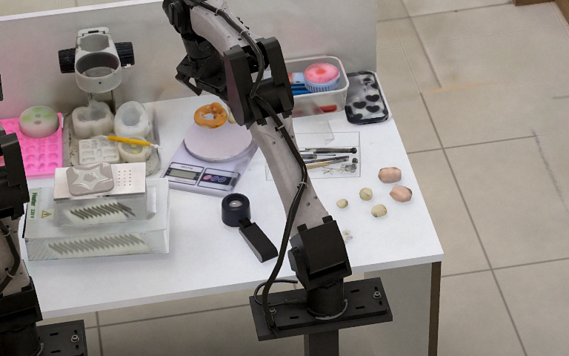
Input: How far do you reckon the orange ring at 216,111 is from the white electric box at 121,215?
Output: 37 cm
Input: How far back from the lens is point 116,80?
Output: 291 cm
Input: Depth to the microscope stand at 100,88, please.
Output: 289 cm
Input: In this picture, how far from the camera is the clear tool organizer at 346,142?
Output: 302 cm
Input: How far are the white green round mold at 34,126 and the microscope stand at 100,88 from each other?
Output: 22 cm
